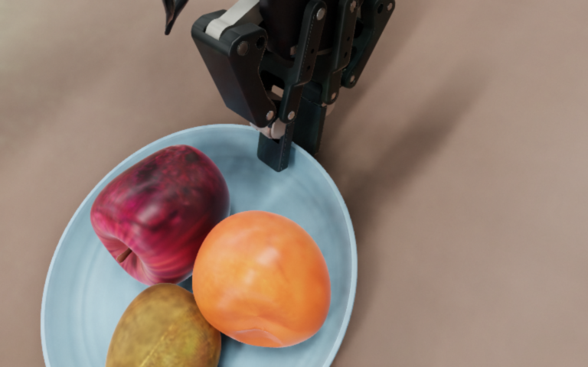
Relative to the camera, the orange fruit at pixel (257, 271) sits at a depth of 20cm.
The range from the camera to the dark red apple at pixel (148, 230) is 22cm.
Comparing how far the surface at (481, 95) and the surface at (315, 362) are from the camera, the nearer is the surface at (315, 362).
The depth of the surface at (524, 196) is 25cm.
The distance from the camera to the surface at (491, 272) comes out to 24cm.
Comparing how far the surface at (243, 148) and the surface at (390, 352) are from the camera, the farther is the surface at (243, 148).
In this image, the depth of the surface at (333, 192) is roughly 25cm.
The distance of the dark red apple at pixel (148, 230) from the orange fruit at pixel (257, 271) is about 6cm.
